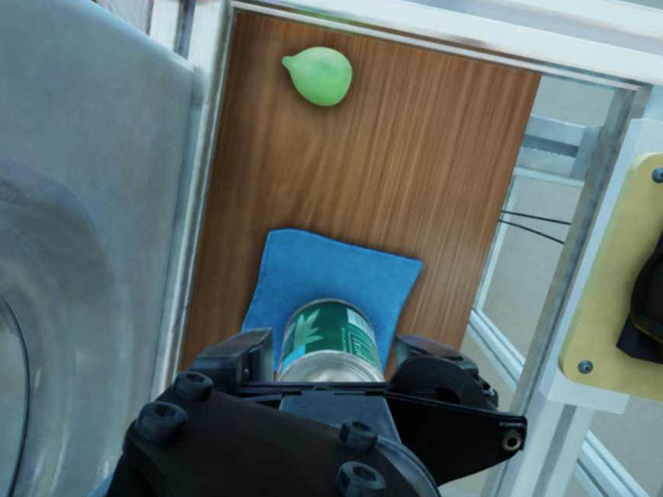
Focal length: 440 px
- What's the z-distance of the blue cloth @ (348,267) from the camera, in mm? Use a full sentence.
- Measured from the camera, the blue cloth @ (348,267) is 311 millimetres away.
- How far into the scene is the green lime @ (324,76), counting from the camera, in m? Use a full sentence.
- The camera sees the green lime @ (324,76) at a depth of 0.257 metres.
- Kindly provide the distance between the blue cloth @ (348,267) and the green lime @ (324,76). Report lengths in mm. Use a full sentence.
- In the real scene, the blue cloth @ (348,267) and the green lime @ (324,76) are separated by 128 millimetres, point to point.
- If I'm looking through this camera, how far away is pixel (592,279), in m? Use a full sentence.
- Measured from the camera, pixel (592,279) is 0.262 metres away.
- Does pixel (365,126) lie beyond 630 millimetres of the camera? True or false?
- false
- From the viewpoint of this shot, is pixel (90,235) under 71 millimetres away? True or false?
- false
